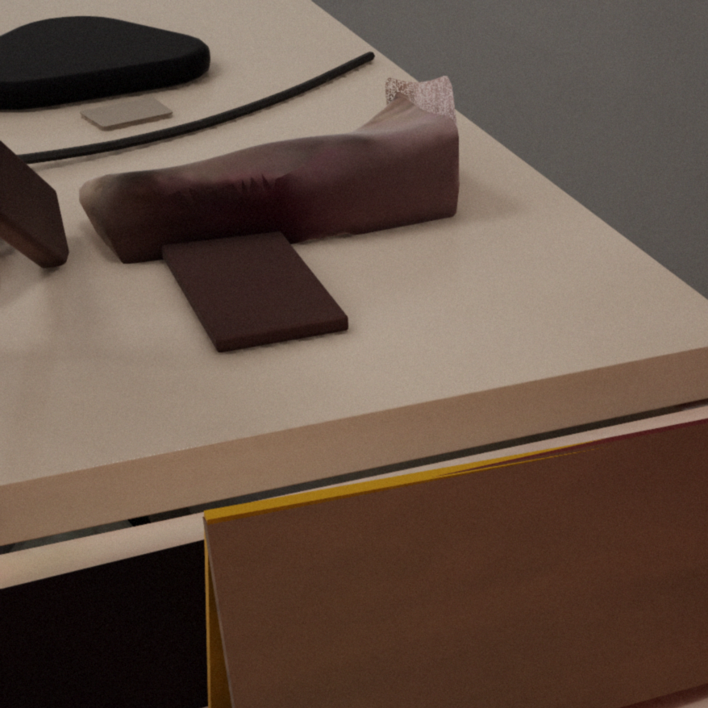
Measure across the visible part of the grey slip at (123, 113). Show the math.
True size ≈ 3.3 cm
Endpoints: (89, 120), (164, 105)
Size in pixels = √((164 - 89)² + (120 - 105)²) = 76 px
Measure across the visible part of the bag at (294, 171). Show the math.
True size ≈ 12.8 cm
Endpoints: (84, 211), (458, 140)
Size in pixels = √((458 - 84)² + (211 - 140)²) = 381 px
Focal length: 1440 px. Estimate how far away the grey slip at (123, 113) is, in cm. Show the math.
Depth = focal length · true size / size in pixels = 1440 · 3.3 / 76 = 62.5 cm
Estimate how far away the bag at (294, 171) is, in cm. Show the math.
Depth = focal length · true size / size in pixels = 1440 · 12.8 / 381 = 48.4 cm
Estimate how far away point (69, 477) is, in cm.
36.2
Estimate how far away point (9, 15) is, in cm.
75.5
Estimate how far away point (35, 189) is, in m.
0.458
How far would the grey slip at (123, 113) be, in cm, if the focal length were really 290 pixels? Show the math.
Depth = focal length · true size / size in pixels = 290 · 3.3 / 76 = 12.6 cm
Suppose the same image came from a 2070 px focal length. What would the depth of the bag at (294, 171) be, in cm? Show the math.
Depth = focal length · true size / size in pixels = 2070 · 12.8 / 381 = 69.5 cm
